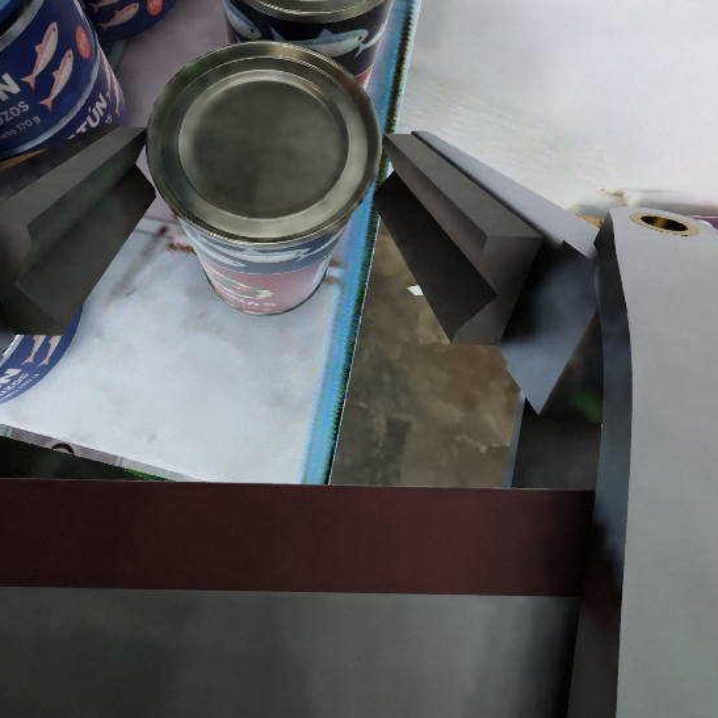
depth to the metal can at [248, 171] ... 8 centimeters
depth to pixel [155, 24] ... 15 centimeters
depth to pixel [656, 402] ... 3 centimeters
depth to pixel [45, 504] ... 2 centimeters
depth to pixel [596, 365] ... 6 centimeters
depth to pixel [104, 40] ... 15 centimeters
